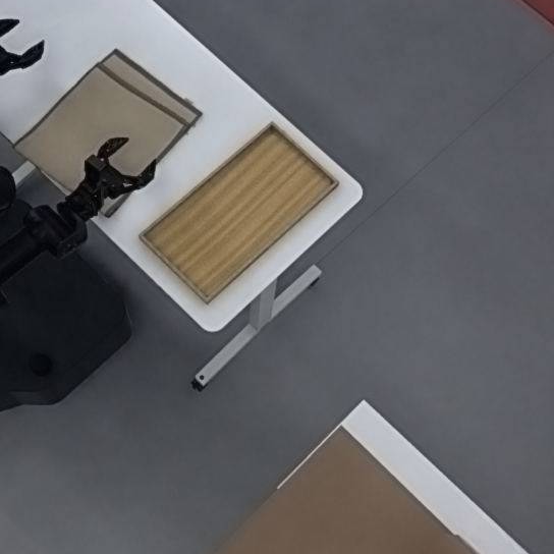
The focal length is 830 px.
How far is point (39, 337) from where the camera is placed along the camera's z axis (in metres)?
2.58

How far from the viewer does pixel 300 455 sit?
280.3 cm

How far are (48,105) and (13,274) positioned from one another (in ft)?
2.03

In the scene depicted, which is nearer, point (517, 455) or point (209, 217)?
point (209, 217)

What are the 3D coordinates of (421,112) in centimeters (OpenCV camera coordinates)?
(57.4, -65.3, 334.7)

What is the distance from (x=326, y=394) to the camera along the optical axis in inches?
113.77

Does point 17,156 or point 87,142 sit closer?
point 87,142

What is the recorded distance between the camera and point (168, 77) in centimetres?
239.8

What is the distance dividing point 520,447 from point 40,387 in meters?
1.64

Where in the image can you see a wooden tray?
(268, 205)

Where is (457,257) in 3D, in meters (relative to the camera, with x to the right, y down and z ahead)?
(0.679, -0.073, 3.118)

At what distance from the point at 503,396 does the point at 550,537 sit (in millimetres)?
502

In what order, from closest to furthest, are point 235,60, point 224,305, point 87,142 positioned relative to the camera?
point 224,305, point 87,142, point 235,60

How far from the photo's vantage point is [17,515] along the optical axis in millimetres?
2676

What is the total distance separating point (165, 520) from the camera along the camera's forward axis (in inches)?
106.15

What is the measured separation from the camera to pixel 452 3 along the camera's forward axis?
3.56 m

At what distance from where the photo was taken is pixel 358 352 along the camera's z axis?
2.96m

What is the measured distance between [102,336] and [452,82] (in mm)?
1786
